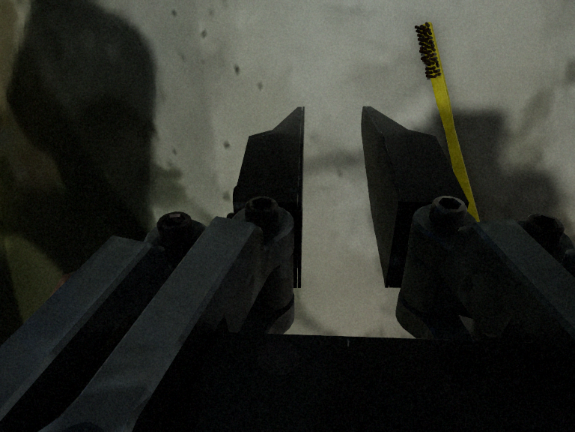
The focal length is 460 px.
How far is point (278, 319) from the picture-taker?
0.078 metres

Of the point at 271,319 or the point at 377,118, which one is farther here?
the point at 377,118

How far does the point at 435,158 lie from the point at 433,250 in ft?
0.091

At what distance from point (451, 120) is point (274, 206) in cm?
33.3

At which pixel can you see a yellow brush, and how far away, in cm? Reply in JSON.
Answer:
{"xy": [454, 151], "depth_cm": 37.0}

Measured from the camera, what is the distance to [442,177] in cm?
8.5

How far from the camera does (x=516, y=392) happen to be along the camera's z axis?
4.7cm

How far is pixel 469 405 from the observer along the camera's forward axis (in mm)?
45

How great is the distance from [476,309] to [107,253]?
4.8cm

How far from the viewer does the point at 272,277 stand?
73 mm

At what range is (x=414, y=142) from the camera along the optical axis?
9.6 centimetres

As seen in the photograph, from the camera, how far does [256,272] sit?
6.4 cm

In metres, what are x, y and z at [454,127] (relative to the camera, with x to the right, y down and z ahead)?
(0.134, -0.071, 0.368)

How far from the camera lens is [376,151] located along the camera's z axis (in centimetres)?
10.3

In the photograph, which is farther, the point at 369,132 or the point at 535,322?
the point at 369,132

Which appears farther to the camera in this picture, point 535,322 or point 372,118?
point 372,118

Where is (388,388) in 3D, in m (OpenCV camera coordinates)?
(0.010, 0.018, 0.047)
